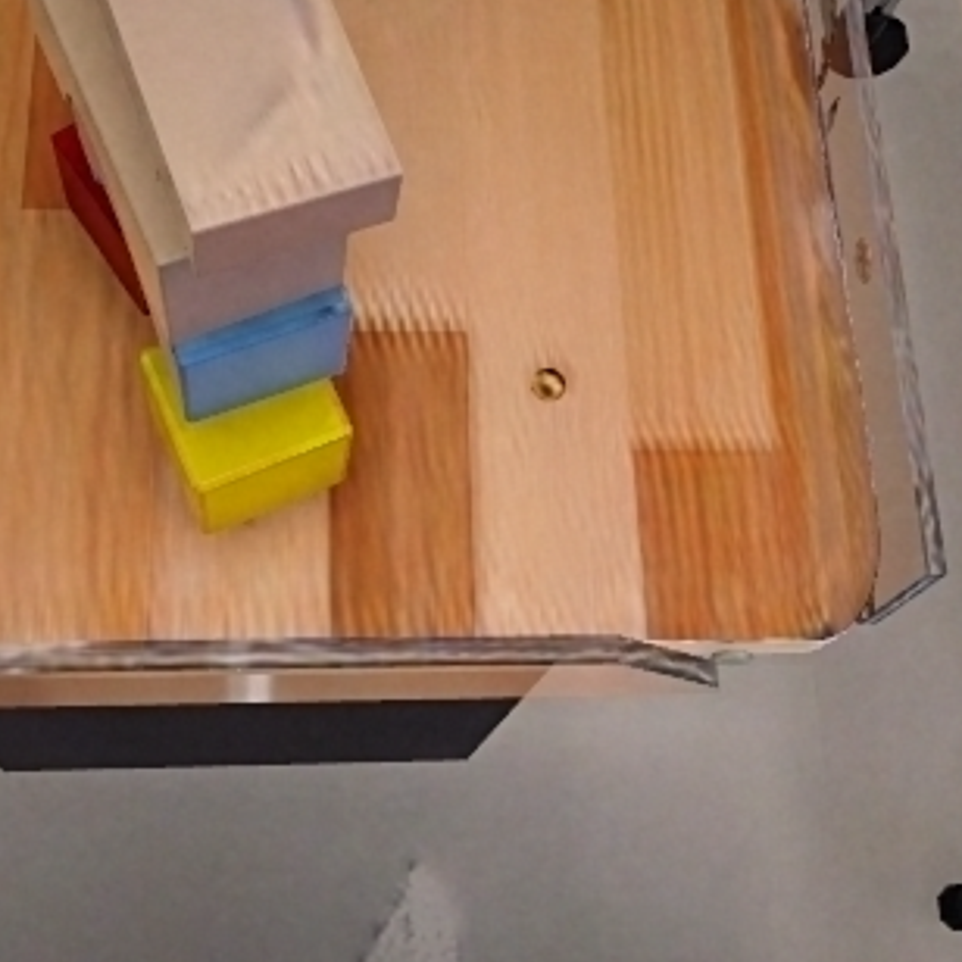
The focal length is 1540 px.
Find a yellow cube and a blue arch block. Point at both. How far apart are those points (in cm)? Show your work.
Yellow cube: at (207, 457), depth ~ 26.3 cm
Blue arch block: at (307, 345), depth ~ 25.1 cm
Offset across the image ~ 2.7 cm
Depth offset = 26.3 - 25.1 = 1.2 cm
Distance = sqrt(offset across the image**2 + depth offset**2) = sqrt(2.7**2 + 1.2**2) = 3.0 cm
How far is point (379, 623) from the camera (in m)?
0.286
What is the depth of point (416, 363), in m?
0.306
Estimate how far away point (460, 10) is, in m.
0.339
